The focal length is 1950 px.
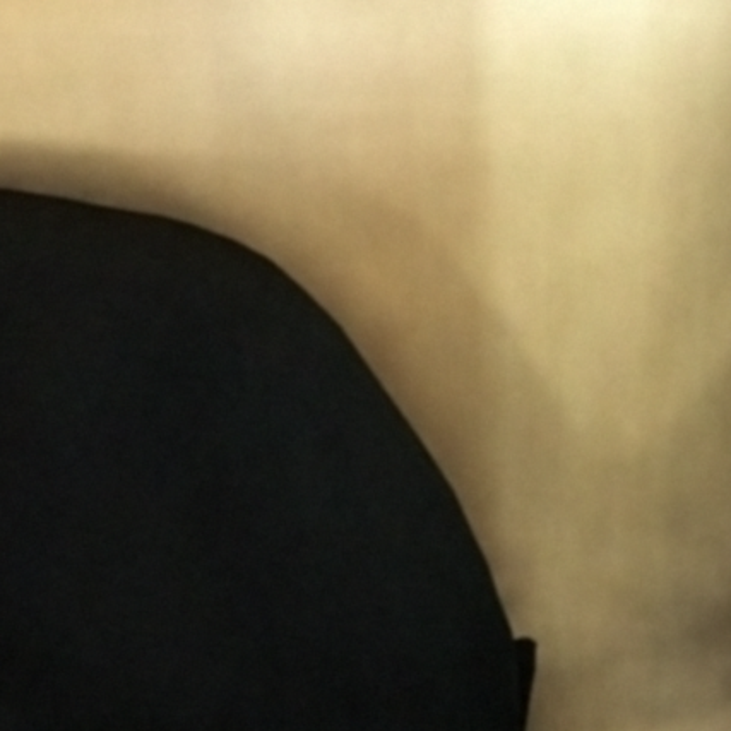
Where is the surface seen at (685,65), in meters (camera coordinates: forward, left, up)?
(0.135, -0.022, 0.021)

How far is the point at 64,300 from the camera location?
0.396 feet

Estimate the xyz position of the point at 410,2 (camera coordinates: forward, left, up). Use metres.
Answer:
(0.131, -0.003, 0.024)

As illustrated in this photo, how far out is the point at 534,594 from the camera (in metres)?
0.155

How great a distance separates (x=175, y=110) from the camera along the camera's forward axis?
0.435ft

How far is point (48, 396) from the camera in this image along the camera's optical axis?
0.120 m

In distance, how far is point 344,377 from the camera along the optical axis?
124 millimetres

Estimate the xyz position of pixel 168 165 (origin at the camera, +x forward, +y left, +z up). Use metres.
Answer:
(0.135, 0.014, 0.014)

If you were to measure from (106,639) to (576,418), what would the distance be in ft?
0.145

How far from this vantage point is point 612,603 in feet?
0.514

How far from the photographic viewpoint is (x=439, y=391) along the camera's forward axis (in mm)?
146

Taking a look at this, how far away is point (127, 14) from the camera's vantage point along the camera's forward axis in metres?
0.129

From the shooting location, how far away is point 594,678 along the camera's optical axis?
0.160 metres
